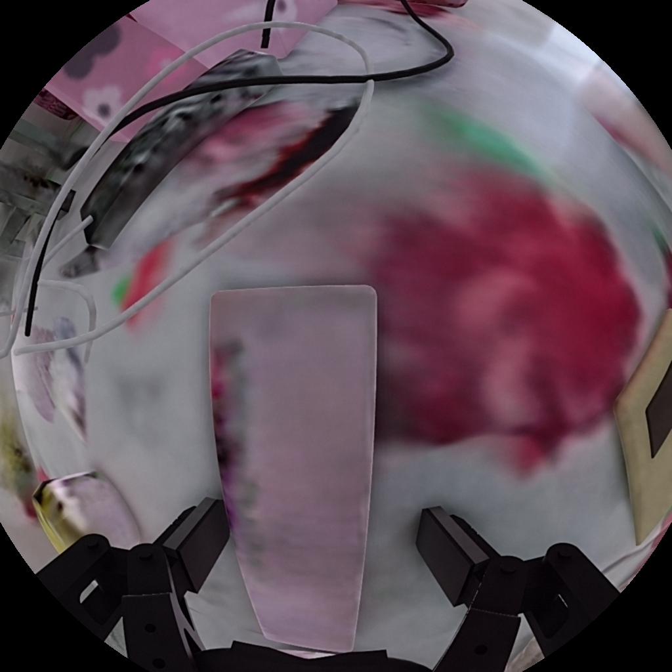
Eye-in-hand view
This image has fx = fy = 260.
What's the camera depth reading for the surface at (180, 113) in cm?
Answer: Relative to the camera, the surface at (180, 113) sits at a depth of 8.3 cm.
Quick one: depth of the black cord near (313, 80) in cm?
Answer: The camera is separated from the black cord near (313, 80) by 7.8 cm.
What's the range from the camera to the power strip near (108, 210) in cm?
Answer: The power strip near (108, 210) appears at a camera distance of 8.9 cm.
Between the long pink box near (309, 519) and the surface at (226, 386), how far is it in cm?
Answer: The vector from the surface at (226, 386) to the long pink box near (309, 519) has a length of 4.9 cm.
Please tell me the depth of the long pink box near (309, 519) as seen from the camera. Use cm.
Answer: From the viewpoint of this photo, the long pink box near (309, 519) is 6.8 cm away.
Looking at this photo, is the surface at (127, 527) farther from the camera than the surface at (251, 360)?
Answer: Yep
